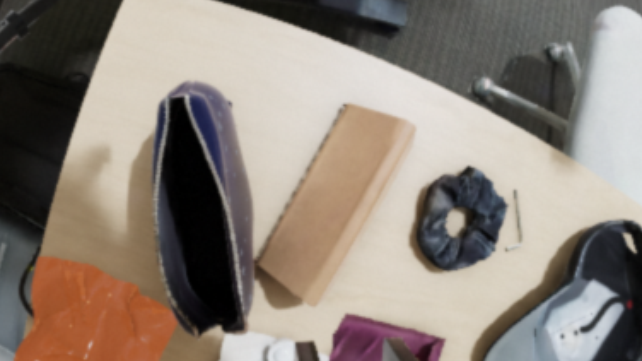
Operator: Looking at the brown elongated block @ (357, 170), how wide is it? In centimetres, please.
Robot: Around 6.6 centimeters, I'd say.
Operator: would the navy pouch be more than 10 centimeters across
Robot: No.
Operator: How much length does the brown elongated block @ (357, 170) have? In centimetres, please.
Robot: Estimated 16.0 centimeters.
